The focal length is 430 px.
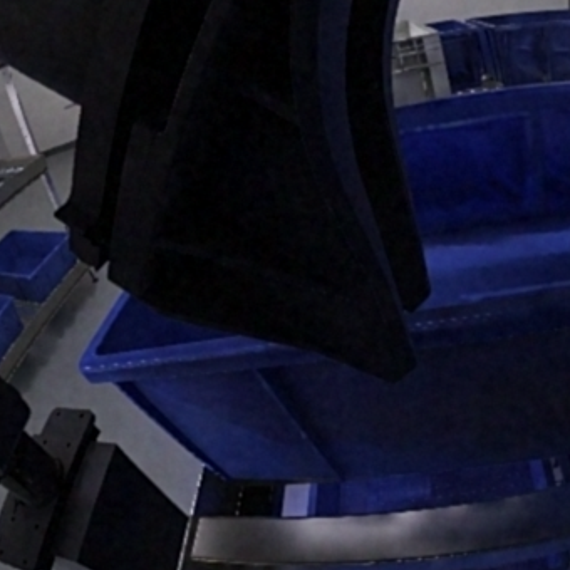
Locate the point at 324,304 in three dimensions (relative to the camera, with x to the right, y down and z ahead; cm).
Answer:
(1.0, 0.5, 10.9)

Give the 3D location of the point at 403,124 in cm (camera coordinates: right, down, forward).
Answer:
(13.0, -18.6, 45.7)

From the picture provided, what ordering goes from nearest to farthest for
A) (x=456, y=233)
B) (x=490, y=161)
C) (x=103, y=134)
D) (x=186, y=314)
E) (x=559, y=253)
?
1. (x=103, y=134)
2. (x=186, y=314)
3. (x=559, y=253)
4. (x=490, y=161)
5. (x=456, y=233)

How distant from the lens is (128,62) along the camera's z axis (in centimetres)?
6.9

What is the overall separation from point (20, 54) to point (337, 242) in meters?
0.10

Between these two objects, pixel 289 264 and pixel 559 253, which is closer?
pixel 289 264

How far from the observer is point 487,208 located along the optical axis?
0.49m

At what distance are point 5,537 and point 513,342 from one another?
49.0cm

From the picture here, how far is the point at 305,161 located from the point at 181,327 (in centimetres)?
30.0

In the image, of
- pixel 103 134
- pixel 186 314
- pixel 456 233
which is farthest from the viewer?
pixel 456 233

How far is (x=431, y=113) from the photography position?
1.442 feet

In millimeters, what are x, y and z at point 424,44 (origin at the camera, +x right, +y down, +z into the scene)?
(182, -343, 516)

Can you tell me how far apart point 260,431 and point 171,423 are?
70 millimetres

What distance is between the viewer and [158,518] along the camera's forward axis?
47.1cm

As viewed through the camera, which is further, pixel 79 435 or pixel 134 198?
pixel 79 435

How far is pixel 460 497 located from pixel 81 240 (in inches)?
34.95

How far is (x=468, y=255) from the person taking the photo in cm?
46.7

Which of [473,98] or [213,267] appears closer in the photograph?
[213,267]

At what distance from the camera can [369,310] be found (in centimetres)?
10.6

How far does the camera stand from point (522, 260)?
0.42 metres

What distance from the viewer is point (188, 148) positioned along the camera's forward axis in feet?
0.25

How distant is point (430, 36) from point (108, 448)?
25.95 inches

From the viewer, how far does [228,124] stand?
8.5cm
